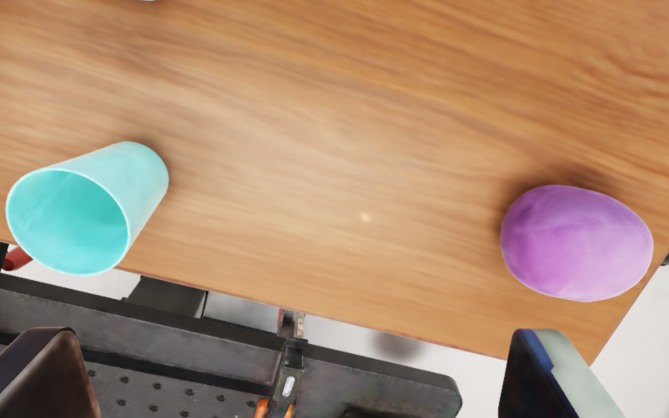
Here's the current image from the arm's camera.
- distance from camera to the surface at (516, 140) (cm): 23.5
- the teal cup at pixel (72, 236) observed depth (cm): 20.2
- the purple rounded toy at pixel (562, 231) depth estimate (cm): 20.2
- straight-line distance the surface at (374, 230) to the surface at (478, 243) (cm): 6.4
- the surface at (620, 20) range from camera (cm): 21.3
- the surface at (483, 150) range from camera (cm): 23.7
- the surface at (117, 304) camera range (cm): 33.8
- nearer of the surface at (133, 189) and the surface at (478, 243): surface at (133, 189)
